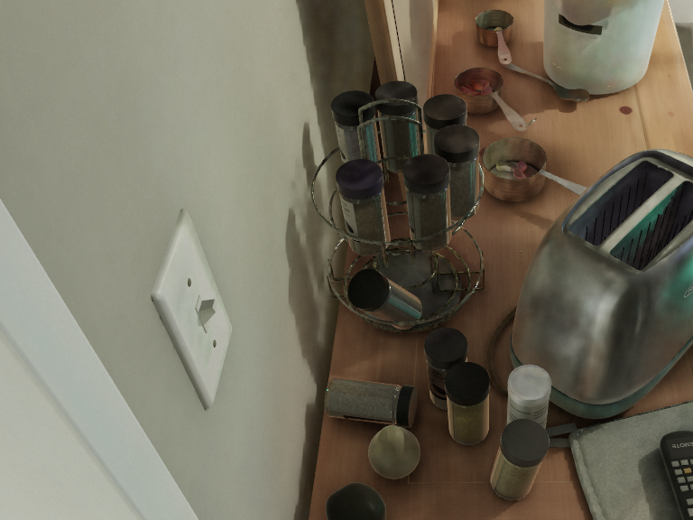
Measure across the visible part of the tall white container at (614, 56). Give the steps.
Physical span ≈ 16.0 cm
Opposite edges: (543, 39), (654, 39)
Span in the image = 654 - 543 = 111 px
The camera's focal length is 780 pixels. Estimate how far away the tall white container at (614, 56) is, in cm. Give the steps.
Depth = focal length × physical span / span in the image = 780 × 16.0 / 111 = 112.4 cm
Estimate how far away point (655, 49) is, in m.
1.24
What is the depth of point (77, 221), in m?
0.35
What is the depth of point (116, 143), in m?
0.39
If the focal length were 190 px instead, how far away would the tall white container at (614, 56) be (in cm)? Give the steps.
Depth = focal length × physical span / span in the image = 190 × 16.0 / 111 = 27.4 cm
